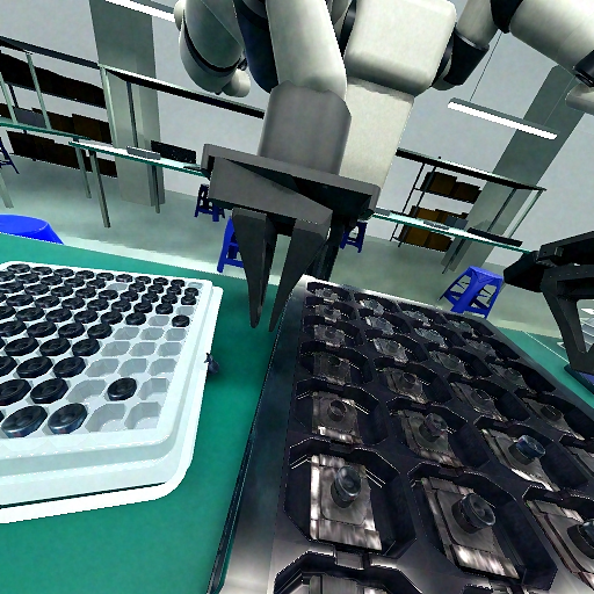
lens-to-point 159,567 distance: 10.3 centimetres
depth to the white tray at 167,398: 13.9 centimetres
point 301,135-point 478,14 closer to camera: Point 301,135
